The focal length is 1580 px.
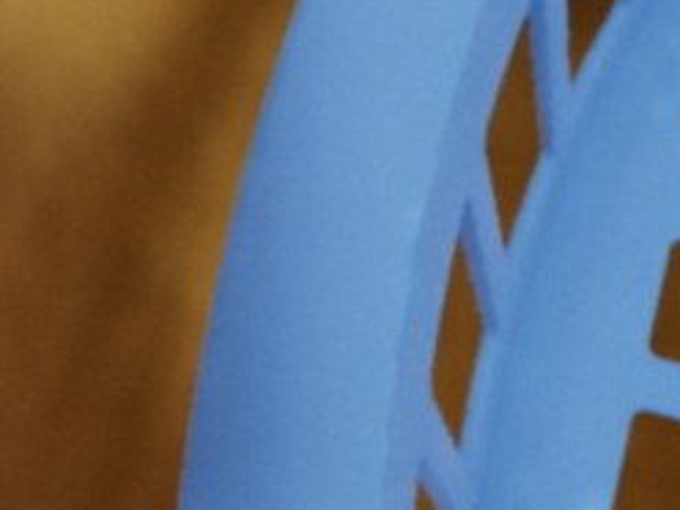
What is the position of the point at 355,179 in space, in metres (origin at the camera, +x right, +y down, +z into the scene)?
(0.001, -0.005, 0.108)

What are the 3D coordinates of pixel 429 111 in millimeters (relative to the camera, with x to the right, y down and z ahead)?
(6, -10, 109)

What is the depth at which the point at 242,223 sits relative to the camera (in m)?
0.107

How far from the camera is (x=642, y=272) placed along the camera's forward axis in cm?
16.6

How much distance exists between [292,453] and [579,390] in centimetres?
6.6

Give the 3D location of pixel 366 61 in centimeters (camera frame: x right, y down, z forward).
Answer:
(0.2, -1.4, 11.1)

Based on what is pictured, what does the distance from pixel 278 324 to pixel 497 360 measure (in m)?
0.054

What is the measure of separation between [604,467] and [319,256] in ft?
0.209

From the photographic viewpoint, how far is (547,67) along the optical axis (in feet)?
0.470

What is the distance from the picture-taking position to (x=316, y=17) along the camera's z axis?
0.367 ft

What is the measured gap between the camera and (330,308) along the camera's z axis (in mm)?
105

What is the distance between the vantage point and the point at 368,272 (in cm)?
10.6

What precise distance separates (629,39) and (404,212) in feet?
0.237

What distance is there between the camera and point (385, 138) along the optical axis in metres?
0.109

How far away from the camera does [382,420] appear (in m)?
0.102

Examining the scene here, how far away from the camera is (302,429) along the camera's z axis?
0.335ft

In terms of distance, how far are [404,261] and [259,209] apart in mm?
10
